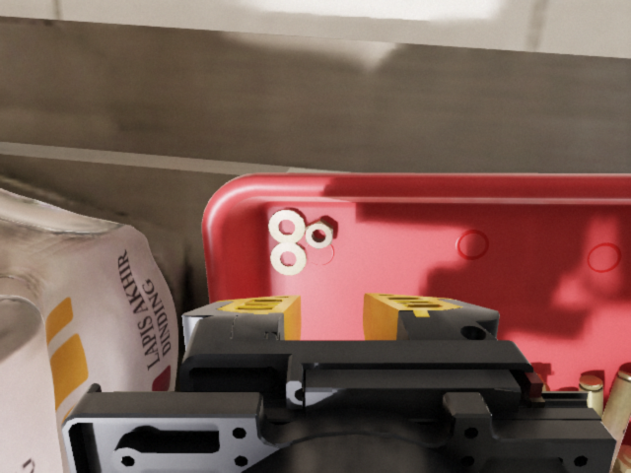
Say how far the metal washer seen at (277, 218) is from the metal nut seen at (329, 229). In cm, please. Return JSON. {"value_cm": 2.7}
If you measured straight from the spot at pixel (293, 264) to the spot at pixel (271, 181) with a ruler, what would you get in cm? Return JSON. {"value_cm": 6.3}
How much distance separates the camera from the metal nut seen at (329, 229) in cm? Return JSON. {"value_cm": 23.7}
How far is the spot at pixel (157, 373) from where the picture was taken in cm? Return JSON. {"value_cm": 33.1}
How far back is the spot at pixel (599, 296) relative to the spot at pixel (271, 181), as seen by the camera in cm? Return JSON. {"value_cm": 3.8}
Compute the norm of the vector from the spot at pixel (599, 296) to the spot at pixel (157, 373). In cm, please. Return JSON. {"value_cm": 27.6}
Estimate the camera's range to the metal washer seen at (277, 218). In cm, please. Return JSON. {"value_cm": 24.2}
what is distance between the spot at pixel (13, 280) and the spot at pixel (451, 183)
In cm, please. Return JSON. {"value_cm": 19.6}
